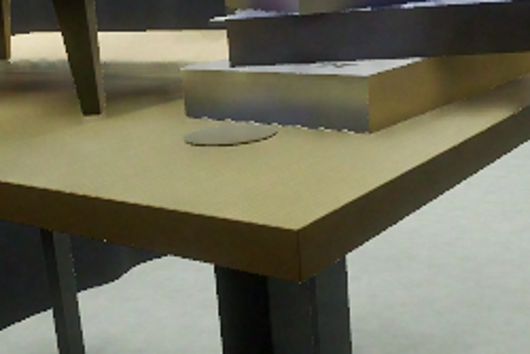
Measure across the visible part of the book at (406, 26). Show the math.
Actual span ≈ 3.7 cm
Edge pixels: (405, 4), (408, 59)
Apparent span = sqrt((408 - 405)^2 + (59 - 4)^2) = 55 px
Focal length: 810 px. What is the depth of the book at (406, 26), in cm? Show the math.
Distance = focal length * actual span / apparent span = 810 * 3.7 / 55 = 54.5 cm
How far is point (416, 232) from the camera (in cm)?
249.5
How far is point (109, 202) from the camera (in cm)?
41.2
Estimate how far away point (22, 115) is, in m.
0.679
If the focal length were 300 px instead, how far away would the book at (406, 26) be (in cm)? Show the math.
Distance = focal length * actual span / apparent span = 300 * 3.7 / 55 = 20.2 cm
